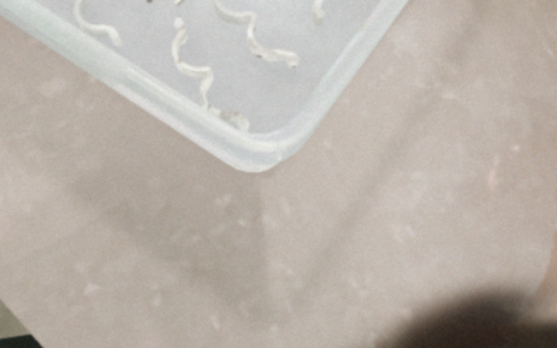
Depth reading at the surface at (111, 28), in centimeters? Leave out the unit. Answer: 22.9
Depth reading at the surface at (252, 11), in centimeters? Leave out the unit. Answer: 24.1
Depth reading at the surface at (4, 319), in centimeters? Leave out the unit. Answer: 79.3
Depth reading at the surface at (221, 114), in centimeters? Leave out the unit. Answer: 22.1
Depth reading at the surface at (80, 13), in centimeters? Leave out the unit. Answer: 23.1
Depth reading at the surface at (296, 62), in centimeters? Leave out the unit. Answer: 23.4
